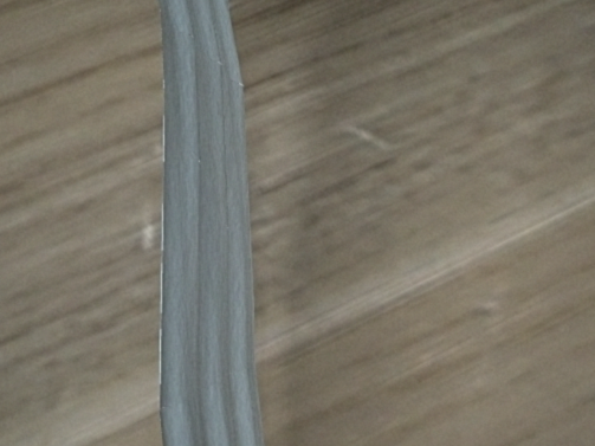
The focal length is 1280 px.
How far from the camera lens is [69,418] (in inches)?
7.33

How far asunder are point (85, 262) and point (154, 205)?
0.015 meters

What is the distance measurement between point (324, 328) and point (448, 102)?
48mm

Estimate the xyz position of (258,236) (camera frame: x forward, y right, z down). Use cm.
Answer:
(20.4, -0.6, 0.2)

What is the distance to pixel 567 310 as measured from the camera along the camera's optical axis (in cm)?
20.0

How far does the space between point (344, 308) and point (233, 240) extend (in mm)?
35

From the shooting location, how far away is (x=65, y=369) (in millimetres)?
190

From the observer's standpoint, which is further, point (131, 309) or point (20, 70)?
point (20, 70)

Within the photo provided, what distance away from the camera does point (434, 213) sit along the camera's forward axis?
8.18 inches

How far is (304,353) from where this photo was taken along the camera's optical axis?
194 millimetres

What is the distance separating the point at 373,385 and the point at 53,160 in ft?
0.211

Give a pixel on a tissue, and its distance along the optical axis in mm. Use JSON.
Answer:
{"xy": [204, 341], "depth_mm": 146}

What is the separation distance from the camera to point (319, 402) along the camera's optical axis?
190 mm

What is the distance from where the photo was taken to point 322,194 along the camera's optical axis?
0.208 m

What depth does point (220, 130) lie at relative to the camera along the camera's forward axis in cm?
16.0

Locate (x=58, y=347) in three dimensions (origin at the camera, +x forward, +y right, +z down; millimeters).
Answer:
(192, -36, 19)

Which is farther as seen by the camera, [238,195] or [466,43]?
[466,43]

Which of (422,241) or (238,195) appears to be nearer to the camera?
(238,195)
